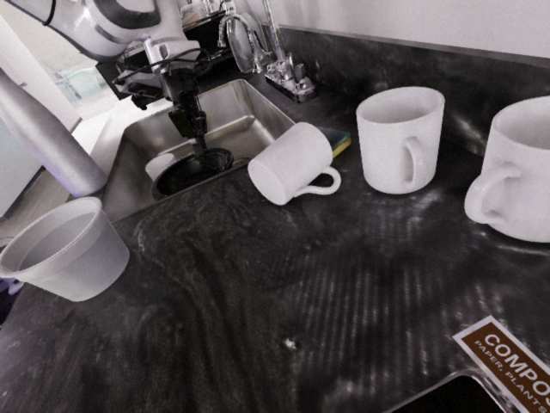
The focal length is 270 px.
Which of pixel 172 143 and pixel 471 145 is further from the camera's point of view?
pixel 172 143

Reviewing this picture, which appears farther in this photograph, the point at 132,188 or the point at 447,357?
the point at 132,188

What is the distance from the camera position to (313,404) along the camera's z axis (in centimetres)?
18.6

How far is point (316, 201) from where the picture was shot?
33.4cm

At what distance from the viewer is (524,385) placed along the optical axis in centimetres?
16.2

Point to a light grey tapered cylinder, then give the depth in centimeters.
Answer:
[15,106], 42.9 centimeters

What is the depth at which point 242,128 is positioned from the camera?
92.1cm

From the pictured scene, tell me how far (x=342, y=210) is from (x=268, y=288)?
0.121 m

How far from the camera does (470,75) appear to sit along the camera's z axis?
0.279m

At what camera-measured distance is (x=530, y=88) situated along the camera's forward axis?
9.19 inches

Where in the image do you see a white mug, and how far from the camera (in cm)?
(414, 124), 24.0 cm

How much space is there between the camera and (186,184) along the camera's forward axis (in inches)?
23.99

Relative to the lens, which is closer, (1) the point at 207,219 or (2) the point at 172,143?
(1) the point at 207,219

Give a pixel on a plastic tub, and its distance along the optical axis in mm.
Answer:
(96, 254), 305 mm

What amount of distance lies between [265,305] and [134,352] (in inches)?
5.14

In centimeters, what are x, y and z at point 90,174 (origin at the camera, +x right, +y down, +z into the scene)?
(-35.1, -6.1, 52.2)

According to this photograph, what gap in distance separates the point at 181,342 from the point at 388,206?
0.804ft

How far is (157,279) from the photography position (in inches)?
12.44

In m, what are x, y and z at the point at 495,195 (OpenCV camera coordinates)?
(0.175, -0.009, 0.217)

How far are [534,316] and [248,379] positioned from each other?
206 mm
